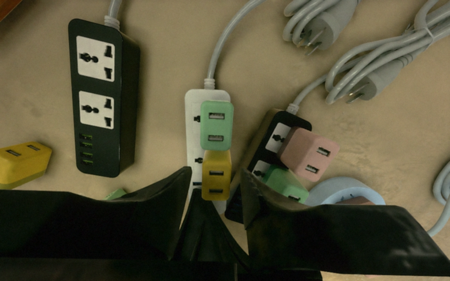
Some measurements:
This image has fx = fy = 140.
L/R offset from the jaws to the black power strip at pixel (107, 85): Left by 0.11m.
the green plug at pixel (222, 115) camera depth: 0.12m.
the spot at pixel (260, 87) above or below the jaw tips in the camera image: Above.
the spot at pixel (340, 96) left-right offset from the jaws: Right by 0.14m.
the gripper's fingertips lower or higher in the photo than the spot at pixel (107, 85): Lower.
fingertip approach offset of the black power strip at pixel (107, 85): 0.06m.
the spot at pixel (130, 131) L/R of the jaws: Left.
